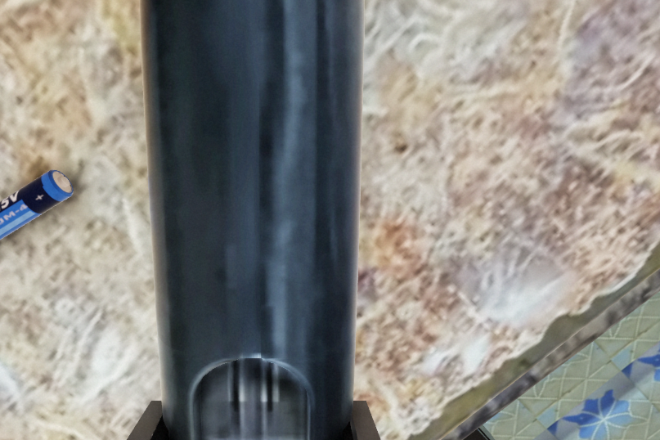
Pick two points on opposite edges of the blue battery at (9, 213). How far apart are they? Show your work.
True size ≈ 1.0 cm
Endpoints: (1, 200), (18, 228)
Apparent size = sqrt((18 - 1)^2 + (228 - 200)^2) = 33 px
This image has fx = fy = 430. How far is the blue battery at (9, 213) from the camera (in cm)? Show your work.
Depth = focal length * true size / apparent size = 430 * 1.0 / 33 = 13.0 cm
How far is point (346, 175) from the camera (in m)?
0.084
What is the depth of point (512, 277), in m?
0.153
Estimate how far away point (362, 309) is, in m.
0.156
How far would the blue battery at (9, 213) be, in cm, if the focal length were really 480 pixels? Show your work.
Depth = focal length * true size / apparent size = 480 * 1.0 / 33 = 14.5 cm
